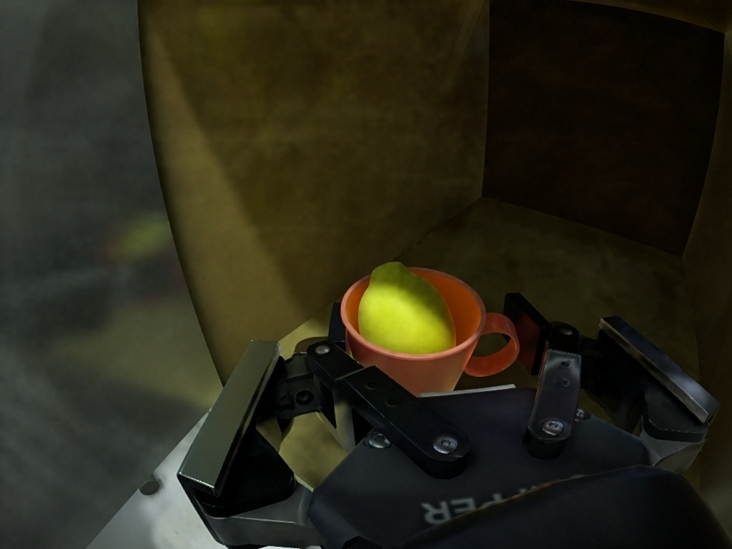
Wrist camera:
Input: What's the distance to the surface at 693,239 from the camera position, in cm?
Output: 26.2 cm
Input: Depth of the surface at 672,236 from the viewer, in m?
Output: 0.296 m
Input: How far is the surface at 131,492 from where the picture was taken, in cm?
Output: 12.3 cm
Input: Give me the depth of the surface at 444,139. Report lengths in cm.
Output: 31.6 cm
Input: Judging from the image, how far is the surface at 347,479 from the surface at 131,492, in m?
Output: 0.131 m
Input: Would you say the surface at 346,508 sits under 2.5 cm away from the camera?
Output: No
